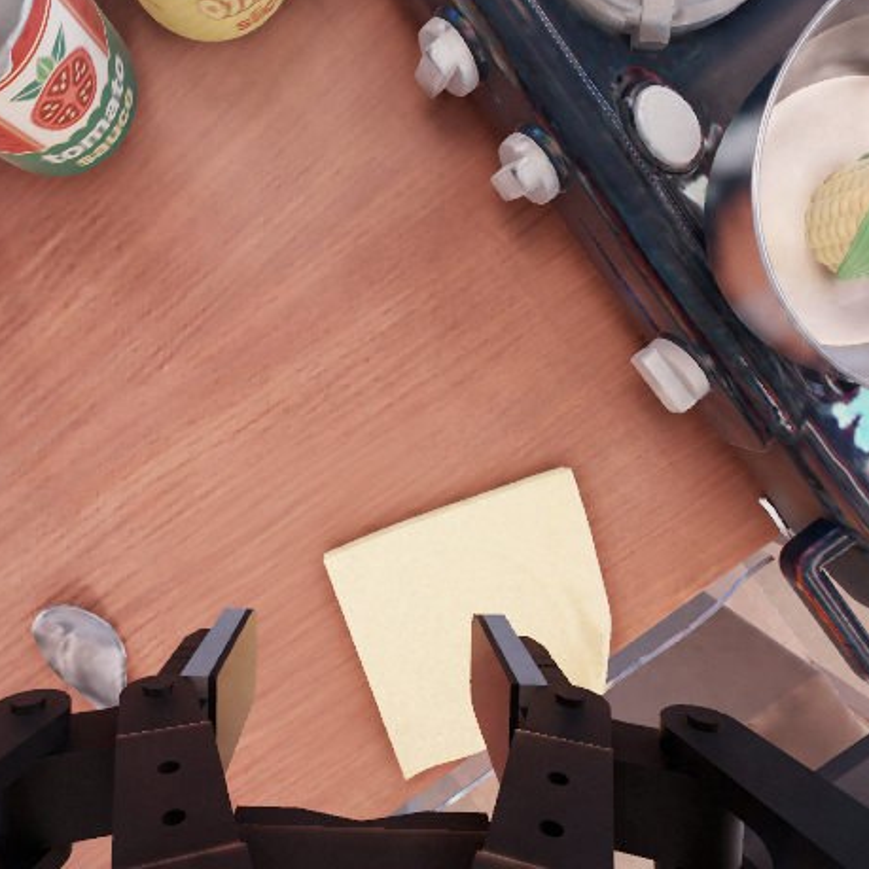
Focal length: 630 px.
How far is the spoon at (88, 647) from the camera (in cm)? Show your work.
Actual span ~ 3.2 cm
Edges: (59, 677), (110, 626)
Span in pixels = sqrt((110 - 59)**2 + (677 - 626)**2) = 72 px
Distance from the camera = focal length * actual span / span in pixels = 630 * 3.2 / 72 = 28.0 cm
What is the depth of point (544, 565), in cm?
25.7
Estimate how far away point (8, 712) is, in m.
0.10
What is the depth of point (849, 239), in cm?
18.3
